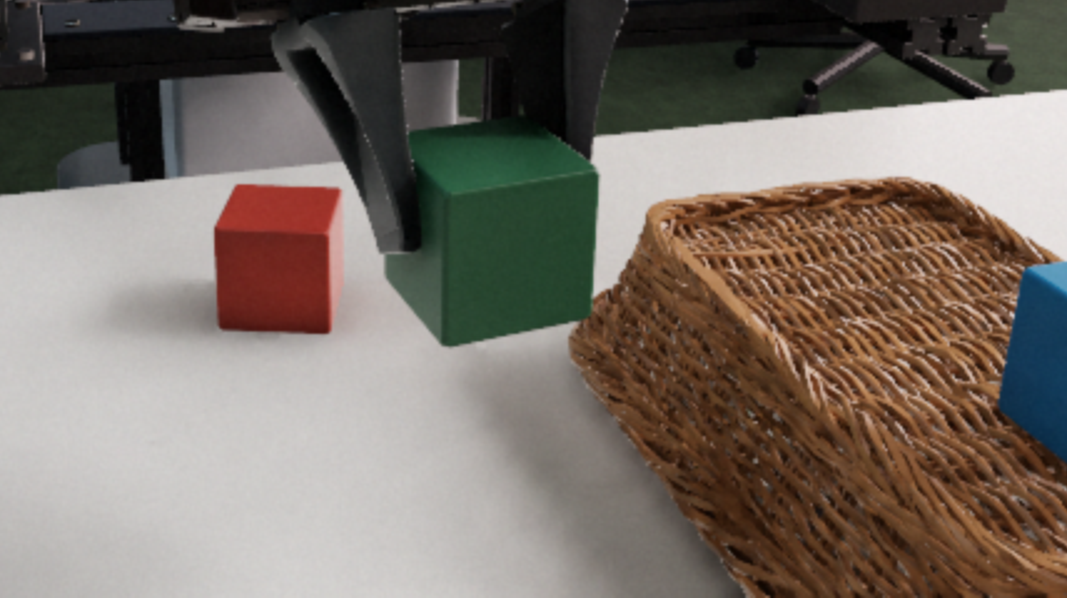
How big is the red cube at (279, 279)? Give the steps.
Real size ~ 6.8 cm
Edge pixels: (279, 184), (279, 333)
Size in pixels = 333 - 184 = 149 px
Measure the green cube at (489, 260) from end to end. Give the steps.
Real size ~ 7.0 cm
Edge pixels: (485, 340), (498, 120)
Size in pixels = sqrt((498 - 485)**2 + (340 - 120)**2) = 220 px
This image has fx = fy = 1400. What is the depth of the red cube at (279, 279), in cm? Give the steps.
Distance from the camera = focal length * real size / size in pixels = 1400 * 6.8 / 149 = 63.9 cm
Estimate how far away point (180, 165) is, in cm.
134.1
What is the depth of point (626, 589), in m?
0.46
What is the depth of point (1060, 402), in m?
0.41
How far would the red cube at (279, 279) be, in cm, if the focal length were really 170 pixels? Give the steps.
Distance from the camera = focal length * real size / size in pixels = 170 * 6.8 / 149 = 7.8 cm
